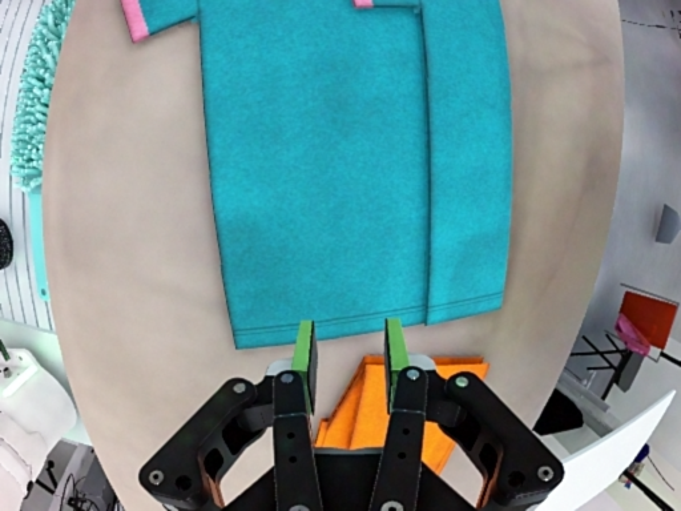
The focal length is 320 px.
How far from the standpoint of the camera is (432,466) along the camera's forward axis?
1.063 ft

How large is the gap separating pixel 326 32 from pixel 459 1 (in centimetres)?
11.9

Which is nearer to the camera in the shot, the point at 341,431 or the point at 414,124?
the point at 414,124

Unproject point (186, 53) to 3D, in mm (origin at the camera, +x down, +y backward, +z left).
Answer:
(-143, -178, 109)

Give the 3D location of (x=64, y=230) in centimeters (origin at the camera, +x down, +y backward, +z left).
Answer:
(-2.0, -19.0, 22.2)

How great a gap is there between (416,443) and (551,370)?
38.7 centimetres

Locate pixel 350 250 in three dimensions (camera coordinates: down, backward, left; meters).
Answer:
(-0.003, -0.238, -0.007)

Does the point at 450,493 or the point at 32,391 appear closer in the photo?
the point at 450,493

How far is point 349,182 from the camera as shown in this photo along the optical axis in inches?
8.81

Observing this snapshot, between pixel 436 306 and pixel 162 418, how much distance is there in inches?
11.08

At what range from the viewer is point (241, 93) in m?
0.191

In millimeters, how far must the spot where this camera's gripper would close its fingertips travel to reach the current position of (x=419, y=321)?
124

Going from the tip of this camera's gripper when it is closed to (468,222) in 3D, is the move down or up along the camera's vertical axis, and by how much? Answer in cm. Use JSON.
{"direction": "up", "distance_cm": 6.9}

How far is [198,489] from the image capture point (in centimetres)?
7.1

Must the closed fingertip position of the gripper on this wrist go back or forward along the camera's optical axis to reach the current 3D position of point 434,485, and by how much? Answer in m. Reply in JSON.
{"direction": "back", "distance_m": 0.087}

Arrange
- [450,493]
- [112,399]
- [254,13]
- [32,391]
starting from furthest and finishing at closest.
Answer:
1. [32,391]
2. [112,399]
3. [254,13]
4. [450,493]

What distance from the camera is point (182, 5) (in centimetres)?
16.1

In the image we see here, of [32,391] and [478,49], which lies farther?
[32,391]

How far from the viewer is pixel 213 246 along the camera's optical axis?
0.221m

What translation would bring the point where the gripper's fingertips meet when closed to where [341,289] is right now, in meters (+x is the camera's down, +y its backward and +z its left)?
(-0.016, -0.083, 0.006)

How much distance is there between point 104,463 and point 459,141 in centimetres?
51.2

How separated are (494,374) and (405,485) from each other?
305 mm

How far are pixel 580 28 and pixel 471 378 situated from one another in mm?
397

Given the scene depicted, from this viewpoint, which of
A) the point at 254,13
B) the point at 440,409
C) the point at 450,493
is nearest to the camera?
the point at 450,493

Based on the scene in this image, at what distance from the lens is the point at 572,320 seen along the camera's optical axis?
0.330 metres

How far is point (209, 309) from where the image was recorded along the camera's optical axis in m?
0.233

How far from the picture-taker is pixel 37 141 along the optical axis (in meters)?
0.232
